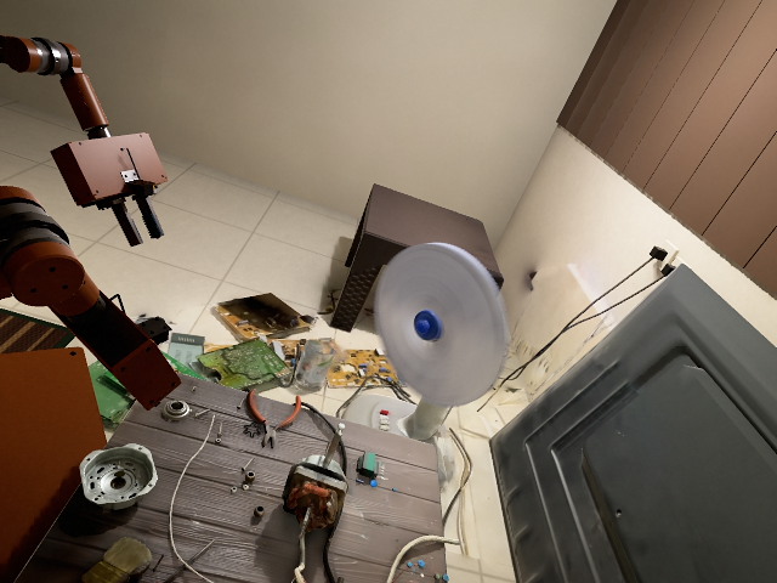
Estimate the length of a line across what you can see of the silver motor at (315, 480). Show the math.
True size ≈ 9.2 cm
Edge pixels: (285, 483), (345, 479)
Size in pixels = √((345 − 285)² + (483 − 479)²) = 60 px
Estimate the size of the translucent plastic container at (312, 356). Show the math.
True size ≈ 15.3 cm
Edge pixels: (304, 386), (323, 342)
Size in pixels = √((323 − 304)² + (386 − 342)²) = 48 px
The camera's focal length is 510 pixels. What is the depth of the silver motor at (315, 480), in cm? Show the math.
Distance = focal length × true size ÷ size in pixels = 510 × 9.2 ÷ 60 = 78.2 cm
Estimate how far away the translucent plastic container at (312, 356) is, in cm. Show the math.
Distance = focal length × true size ÷ size in pixels = 510 × 15.3 ÷ 48 = 162.6 cm
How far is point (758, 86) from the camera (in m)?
1.309
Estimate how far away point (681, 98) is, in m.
1.619
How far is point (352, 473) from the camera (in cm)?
87.2
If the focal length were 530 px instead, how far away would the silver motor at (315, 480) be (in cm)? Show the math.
Distance = focal length × true size ÷ size in pixels = 530 × 9.2 ÷ 60 = 81.3 cm
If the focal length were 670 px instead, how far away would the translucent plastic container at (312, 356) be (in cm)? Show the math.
Distance = focal length × true size ÷ size in pixels = 670 × 15.3 ÷ 48 = 213.6 cm
